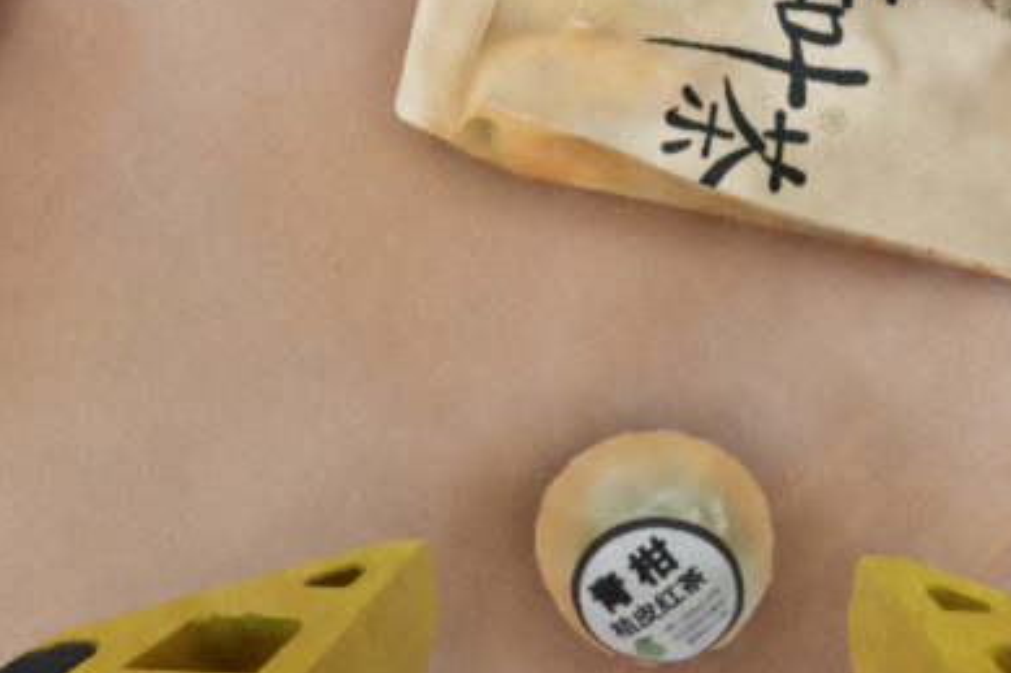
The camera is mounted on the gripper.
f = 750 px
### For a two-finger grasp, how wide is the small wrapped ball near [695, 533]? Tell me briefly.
roughly 35 mm

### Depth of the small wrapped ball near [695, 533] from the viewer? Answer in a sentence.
It's about 103 mm away.

